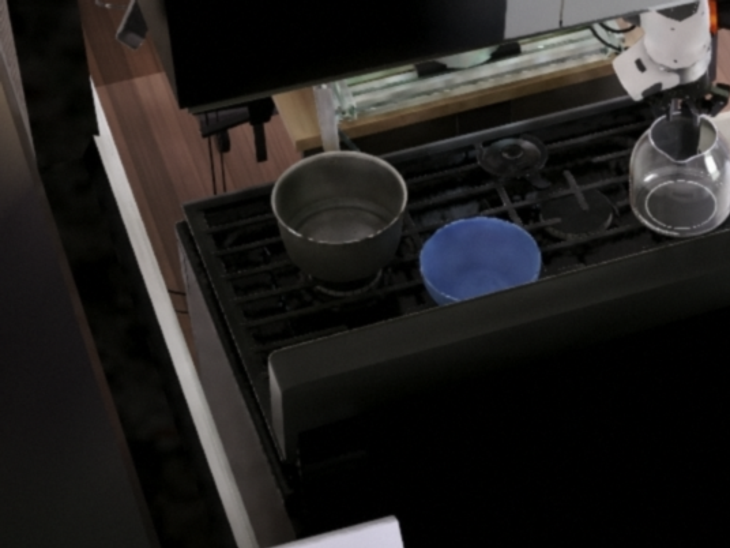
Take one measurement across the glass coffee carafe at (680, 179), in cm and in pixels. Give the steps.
Actual size: about 17.1 cm
Edge pixels: (640, 220), (724, 136)
Apparent size = sqrt((724 - 640)^2 + (220 - 136)^2) = 119 px
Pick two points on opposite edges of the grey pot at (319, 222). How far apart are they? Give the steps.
Actual size: about 17.3 cm
Edge pixels: (290, 167), (402, 212)
Apparent size = sqrt((402 - 290)^2 + (212 - 167)^2) = 121 px
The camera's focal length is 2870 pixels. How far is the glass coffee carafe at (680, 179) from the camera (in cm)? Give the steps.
Distance from the camera = focal length * actual size / apparent size = 2870 * 17.1 / 119 = 412.4 cm
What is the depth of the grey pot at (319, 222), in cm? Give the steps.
Distance from the camera = focal length * actual size / apparent size = 2870 * 17.3 / 121 = 410.3 cm
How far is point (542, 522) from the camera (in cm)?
397.8
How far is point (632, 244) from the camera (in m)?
4.206
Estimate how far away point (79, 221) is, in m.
4.224
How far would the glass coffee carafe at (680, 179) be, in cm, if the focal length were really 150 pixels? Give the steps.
Distance from the camera = focal length * actual size / apparent size = 150 * 17.1 / 119 = 21.6 cm
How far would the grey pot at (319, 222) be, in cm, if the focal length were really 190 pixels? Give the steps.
Distance from the camera = focal length * actual size / apparent size = 190 * 17.3 / 121 = 27.2 cm
